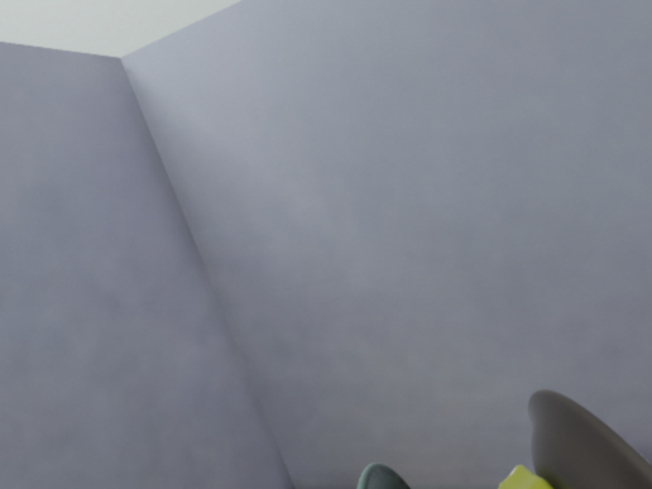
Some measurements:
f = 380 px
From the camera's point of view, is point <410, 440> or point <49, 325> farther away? Point <410, 440> is farther.
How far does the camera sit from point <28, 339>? Around 39.1cm.
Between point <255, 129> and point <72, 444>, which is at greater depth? Farther: point <255, 129>
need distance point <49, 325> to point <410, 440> Estimated: 60.8cm.
